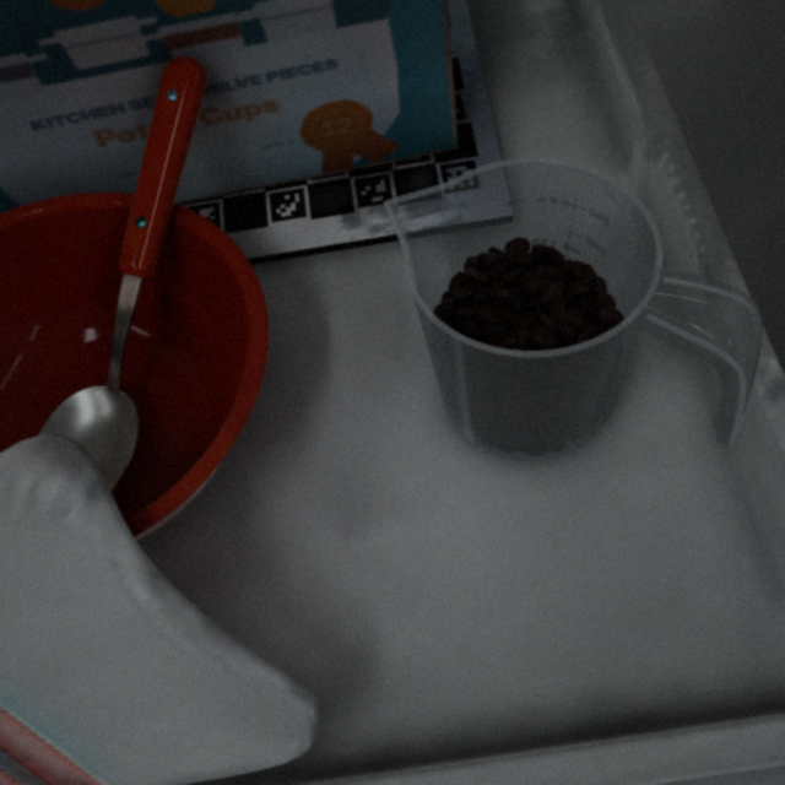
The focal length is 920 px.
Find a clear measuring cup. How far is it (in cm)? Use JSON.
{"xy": [606, 216], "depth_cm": 32.2}
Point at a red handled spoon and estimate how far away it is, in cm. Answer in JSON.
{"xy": [166, 156], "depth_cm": 35.2}
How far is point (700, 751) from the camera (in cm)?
26.5
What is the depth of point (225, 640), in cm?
26.3
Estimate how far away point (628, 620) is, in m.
0.318
